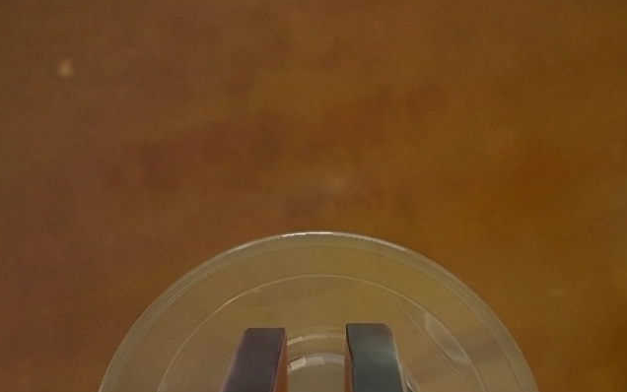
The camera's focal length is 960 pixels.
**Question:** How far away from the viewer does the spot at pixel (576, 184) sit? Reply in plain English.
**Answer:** About 17.9 cm.

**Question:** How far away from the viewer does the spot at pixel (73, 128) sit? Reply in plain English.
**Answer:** About 18.3 cm.

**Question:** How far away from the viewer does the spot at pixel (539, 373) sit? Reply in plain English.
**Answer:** About 17.3 cm.

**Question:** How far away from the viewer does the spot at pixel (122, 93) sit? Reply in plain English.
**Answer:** About 18.4 cm.

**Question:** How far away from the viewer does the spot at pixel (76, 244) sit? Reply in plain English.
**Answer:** About 17.9 cm.

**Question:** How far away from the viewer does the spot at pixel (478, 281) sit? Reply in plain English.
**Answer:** About 17.6 cm.

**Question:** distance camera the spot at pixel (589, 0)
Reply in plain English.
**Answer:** Maybe 18.6 cm.

